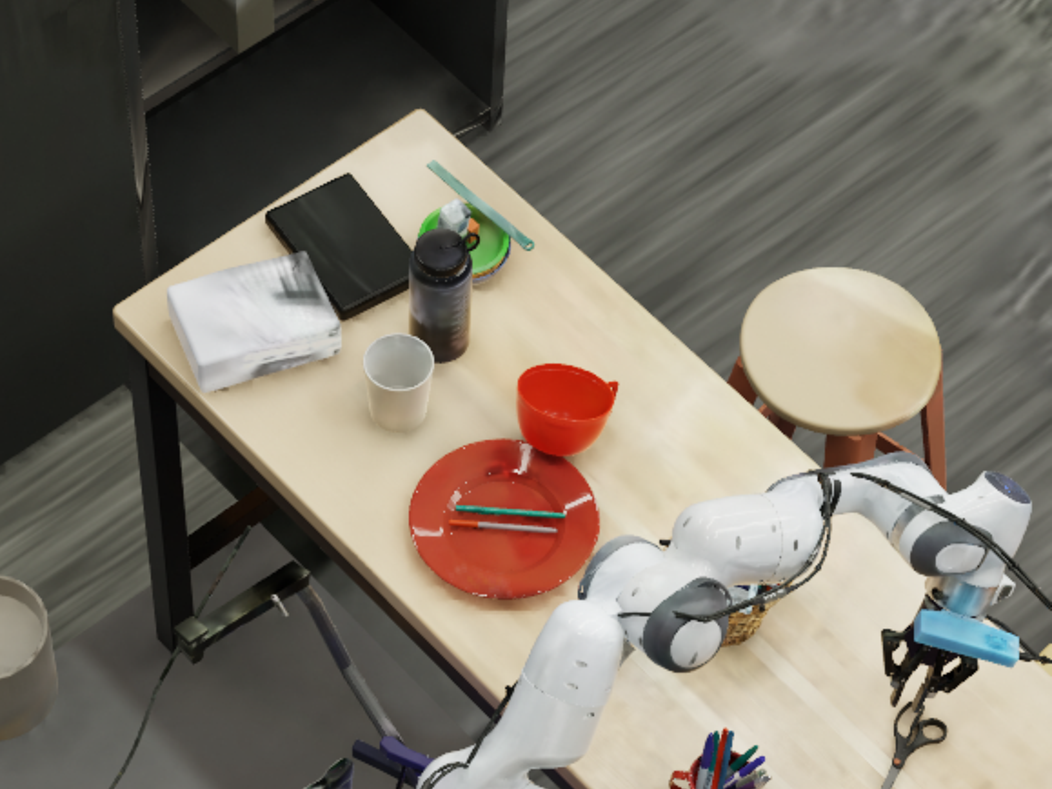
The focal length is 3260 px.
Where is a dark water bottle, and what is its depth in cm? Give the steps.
Pixel: (444, 339)
Edges: (409, 306), (470, 306)
Size in the image = 470 - 409 = 61 px
Real size: about 8.7 cm
Depth = focal length * real size / size in the image = 3260 * 8.7 / 61 = 465.0 cm
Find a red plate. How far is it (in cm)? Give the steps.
Pixel: (535, 475)
Edges: (408, 519), (599, 519)
Size in the image = 599 - 408 = 191 px
Real size: about 26.5 cm
Depth = focal length * real size / size in the image = 3260 * 26.5 / 191 = 452.3 cm
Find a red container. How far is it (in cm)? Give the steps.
Pixel: (569, 397)
Edges: (516, 398), (606, 421)
Size in the image = sqrt((606 - 516)^2 + (421 - 398)^2) = 93 px
Real size: about 12.9 cm
Depth = focal length * real size / size in the image = 3260 * 12.9 / 93 = 452.2 cm
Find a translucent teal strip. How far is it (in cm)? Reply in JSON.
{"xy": [524, 240], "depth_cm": 475.3}
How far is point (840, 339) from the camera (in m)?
5.121
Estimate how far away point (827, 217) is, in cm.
604.9
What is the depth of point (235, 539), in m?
5.380
